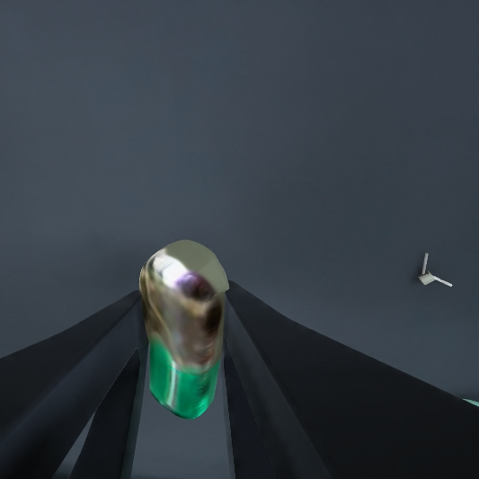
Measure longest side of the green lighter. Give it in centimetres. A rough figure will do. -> 4 cm
